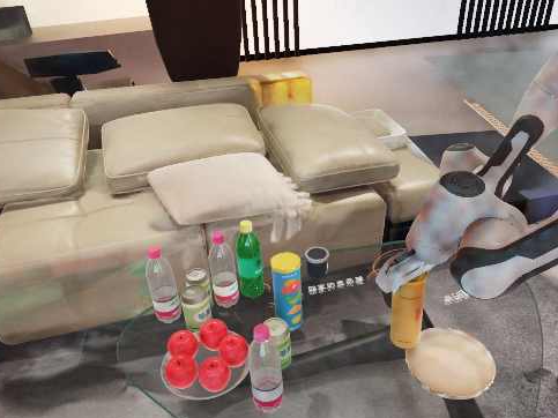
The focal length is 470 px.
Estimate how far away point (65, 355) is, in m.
1.632
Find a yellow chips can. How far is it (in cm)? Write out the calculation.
Position in the image: (402, 310)
Edges: (391, 307), (422, 310)
Size in the image = √((422 - 391)² + (310 - 307)²) = 31 px
Actual size ≈ 6.5 cm
Distance = focal length · actual size / size in the image = 470 · 6.5 / 31 = 98.5 cm
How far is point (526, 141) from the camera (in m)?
1.036
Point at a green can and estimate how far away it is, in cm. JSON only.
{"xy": [192, 295], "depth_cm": 113.9}
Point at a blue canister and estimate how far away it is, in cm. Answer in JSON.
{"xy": [292, 298], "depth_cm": 112.0}
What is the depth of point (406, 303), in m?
0.981
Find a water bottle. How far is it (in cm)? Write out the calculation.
Position in the image: (269, 374)
Edges: (249, 369), (280, 365)
Size in the image = √((280 - 249)² + (369 - 365)²) = 31 px
Actual size ≈ 6.0 cm
Distance = focal length · actual size / size in the image = 470 · 6.0 / 31 = 91.0 cm
